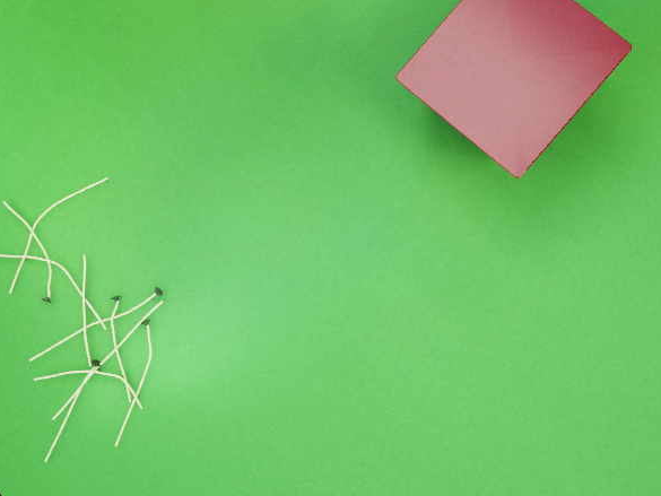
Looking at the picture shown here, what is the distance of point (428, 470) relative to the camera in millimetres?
797

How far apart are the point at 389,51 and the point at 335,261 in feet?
0.70

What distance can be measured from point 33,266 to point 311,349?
11.63 inches

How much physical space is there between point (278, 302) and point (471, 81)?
0.959ft

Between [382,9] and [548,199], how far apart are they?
0.25m

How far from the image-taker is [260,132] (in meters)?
0.85

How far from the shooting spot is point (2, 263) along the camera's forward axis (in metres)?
0.88

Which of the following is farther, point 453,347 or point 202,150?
point 202,150

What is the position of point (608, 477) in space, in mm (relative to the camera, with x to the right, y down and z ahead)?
(252, 208, 773)

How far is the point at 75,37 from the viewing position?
2.909 feet

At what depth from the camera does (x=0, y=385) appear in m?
0.87

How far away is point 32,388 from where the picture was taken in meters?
0.86

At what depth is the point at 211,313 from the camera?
84.1cm

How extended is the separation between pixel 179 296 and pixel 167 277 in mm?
22

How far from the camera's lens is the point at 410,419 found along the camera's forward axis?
0.80 meters

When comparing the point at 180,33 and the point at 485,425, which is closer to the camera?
the point at 485,425

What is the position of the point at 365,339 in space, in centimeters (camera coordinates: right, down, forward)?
(3.3, 8.7, 81.6)

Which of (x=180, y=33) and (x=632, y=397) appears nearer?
(x=632, y=397)

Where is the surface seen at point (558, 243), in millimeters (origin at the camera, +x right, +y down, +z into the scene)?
(214, -4, 797)

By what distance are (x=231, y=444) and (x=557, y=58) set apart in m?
0.46

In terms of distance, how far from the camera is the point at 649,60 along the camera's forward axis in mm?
798
